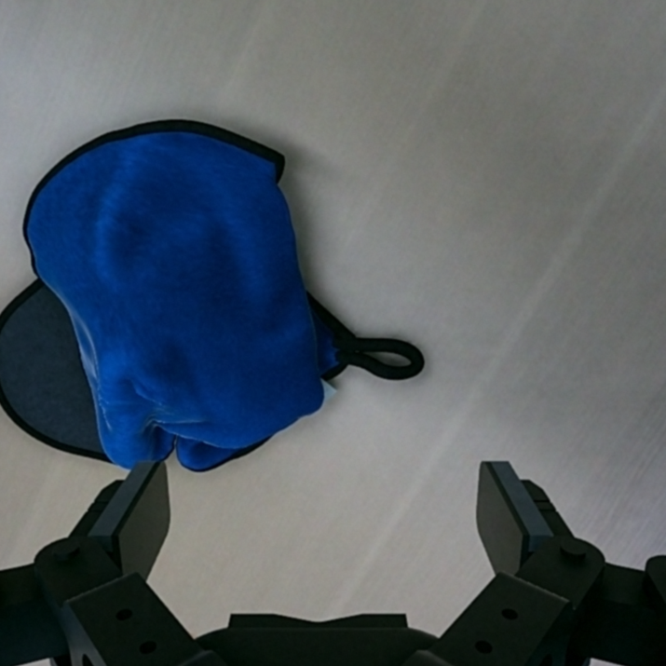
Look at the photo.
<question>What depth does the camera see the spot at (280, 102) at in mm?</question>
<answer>287</answer>
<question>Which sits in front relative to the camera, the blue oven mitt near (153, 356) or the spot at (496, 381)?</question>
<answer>blue oven mitt near (153, 356)</answer>
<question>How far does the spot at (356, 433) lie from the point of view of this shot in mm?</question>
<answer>332</answer>
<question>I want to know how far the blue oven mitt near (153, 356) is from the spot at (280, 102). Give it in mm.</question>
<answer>136</answer>
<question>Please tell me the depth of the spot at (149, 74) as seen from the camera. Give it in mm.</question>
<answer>284</answer>
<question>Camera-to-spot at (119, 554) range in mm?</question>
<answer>127</answer>
